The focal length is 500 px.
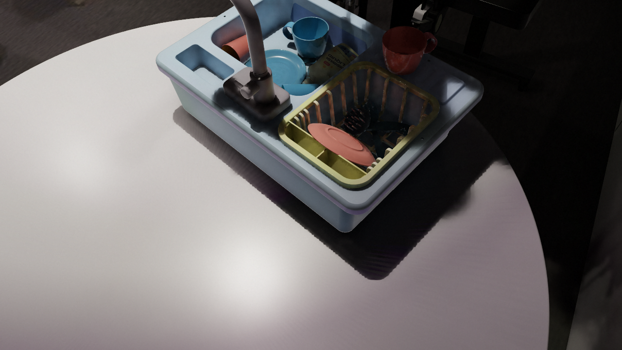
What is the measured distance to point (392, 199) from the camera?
67.4 centimetres

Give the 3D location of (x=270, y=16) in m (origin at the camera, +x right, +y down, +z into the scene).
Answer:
(-0.067, -0.261, 0.817)

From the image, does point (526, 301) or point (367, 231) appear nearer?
point (526, 301)

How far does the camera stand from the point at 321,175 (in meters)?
0.580

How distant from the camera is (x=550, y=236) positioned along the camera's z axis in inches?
70.92

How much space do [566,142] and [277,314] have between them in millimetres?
1862

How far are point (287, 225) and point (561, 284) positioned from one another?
1.395 metres

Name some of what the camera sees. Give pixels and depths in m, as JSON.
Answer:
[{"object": "blue cup", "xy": [306, 29], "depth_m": 0.798}, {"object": "grey toy faucet", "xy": [257, 92], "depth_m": 0.612}, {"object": "mug", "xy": [400, 59], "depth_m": 0.637}, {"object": "toy kitchen utensil", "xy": [356, 124], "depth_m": 0.678}, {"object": "toy plate", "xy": [365, 157], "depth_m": 0.609}, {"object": "yellow dish rack", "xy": [320, 154], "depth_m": 0.593}]

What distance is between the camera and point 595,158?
2.002 m

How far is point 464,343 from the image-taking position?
1.827 ft

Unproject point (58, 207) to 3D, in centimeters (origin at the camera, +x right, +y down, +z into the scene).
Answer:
(-34.7, 4.4, 68.3)

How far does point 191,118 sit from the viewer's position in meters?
0.775

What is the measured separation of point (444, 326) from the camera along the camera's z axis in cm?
56.9

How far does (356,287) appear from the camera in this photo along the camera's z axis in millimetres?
601

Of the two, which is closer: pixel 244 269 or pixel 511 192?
pixel 244 269

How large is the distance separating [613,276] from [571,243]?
38.9 cm

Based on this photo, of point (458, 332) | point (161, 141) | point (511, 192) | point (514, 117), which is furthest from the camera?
point (514, 117)

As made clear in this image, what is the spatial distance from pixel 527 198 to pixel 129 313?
1678 millimetres
